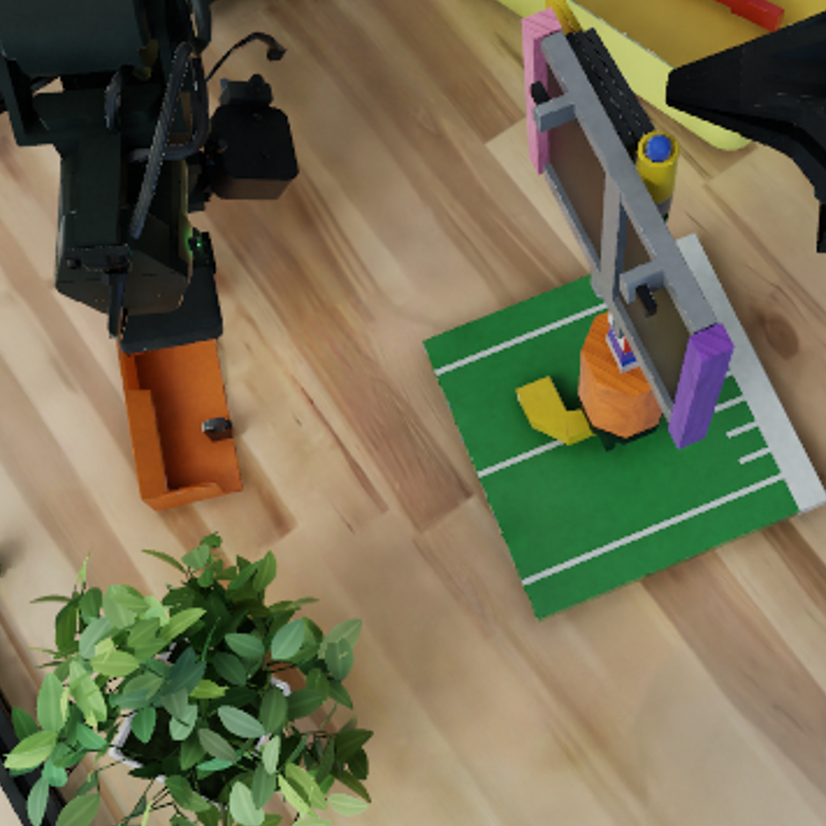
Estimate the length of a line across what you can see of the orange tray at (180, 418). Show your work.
Physical size ≈ 5.8 cm
Edge pixels: (130, 427), (229, 411)
Size in pixels = √((229 - 130)² + (427 - 411)²) = 100 px
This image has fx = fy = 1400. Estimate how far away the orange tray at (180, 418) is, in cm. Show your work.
Depth = focal length × physical size / size in pixels = 1400 × 5.8 / 100 = 81.2 cm
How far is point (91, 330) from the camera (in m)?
0.832
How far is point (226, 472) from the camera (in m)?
0.795
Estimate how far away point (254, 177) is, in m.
0.729
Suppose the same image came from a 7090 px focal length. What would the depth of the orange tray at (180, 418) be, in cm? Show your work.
Depth = focal length × physical size / size in pixels = 7090 × 5.8 / 100 = 411.2 cm
